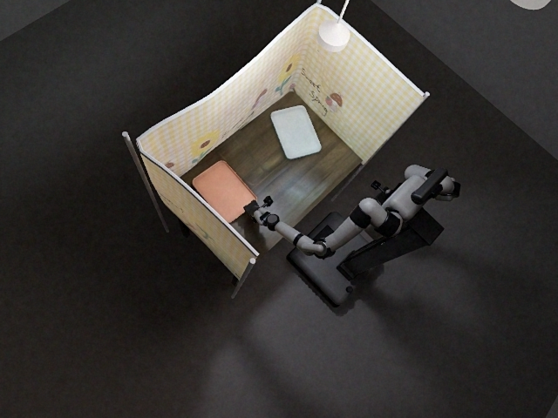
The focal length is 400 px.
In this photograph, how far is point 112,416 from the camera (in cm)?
235.1

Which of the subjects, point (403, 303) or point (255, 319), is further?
point (403, 303)

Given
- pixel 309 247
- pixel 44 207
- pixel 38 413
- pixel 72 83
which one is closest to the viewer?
pixel 309 247

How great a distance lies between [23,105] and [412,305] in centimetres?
312.4

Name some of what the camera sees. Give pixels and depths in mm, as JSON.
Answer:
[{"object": "white tray", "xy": [295, 144], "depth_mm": 2236}]

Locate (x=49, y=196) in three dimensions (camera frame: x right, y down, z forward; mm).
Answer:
(-1546, -85, 2671)

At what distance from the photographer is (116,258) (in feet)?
8.60

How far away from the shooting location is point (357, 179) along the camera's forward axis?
10.095ft

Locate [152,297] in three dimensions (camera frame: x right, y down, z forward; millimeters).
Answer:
(-826, 576, 2584)

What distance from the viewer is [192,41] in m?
3.21

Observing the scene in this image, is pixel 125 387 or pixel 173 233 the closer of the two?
pixel 125 387

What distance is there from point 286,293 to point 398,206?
136.0cm

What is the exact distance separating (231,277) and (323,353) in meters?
0.80

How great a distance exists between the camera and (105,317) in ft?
8.22

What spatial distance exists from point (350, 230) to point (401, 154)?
72.42 inches

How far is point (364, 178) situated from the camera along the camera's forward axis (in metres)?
3.09

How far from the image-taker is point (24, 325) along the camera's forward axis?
242.1 cm

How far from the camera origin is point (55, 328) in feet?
8.01
